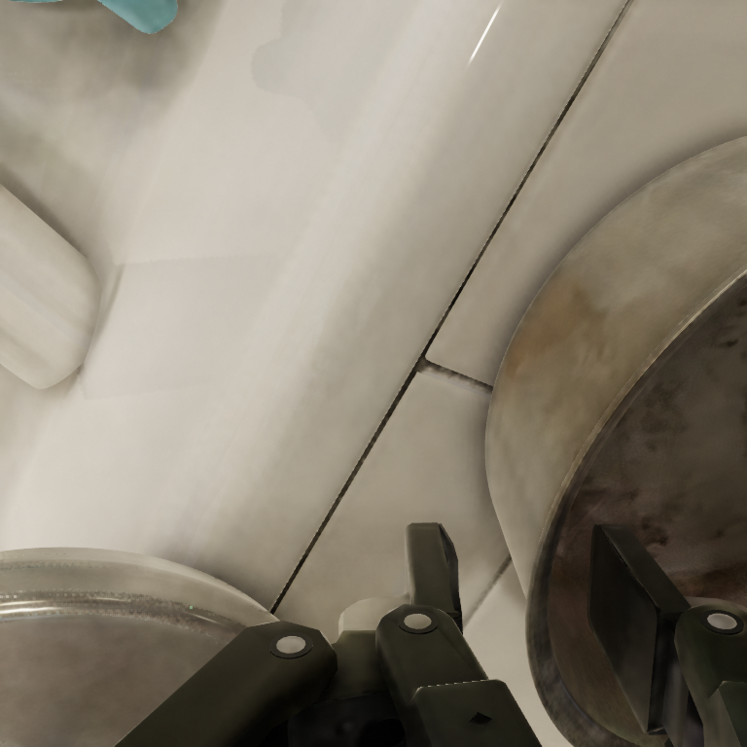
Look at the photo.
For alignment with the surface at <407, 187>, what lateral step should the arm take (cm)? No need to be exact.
Something like 2 cm to the left.
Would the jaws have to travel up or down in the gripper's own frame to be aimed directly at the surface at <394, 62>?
The gripper should go up.
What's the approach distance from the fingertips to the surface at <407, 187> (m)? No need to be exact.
Approximately 0.02 m.
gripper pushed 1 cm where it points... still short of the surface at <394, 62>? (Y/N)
Y.
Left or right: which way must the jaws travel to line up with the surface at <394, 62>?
left
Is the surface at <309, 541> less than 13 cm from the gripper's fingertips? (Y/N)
Y.
